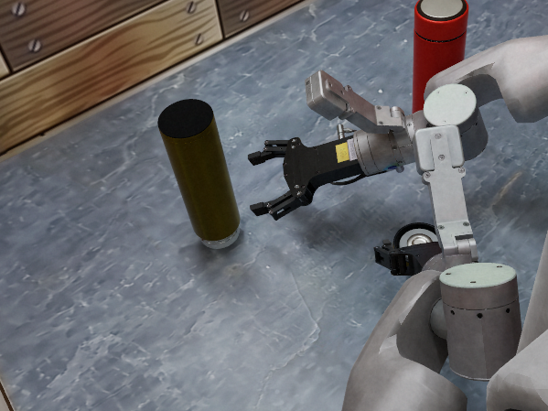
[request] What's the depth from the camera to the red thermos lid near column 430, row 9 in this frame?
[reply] 0.882 meters
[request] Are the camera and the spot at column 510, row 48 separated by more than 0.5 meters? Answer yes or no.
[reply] yes
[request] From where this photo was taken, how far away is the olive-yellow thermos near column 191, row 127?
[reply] 0.804 meters
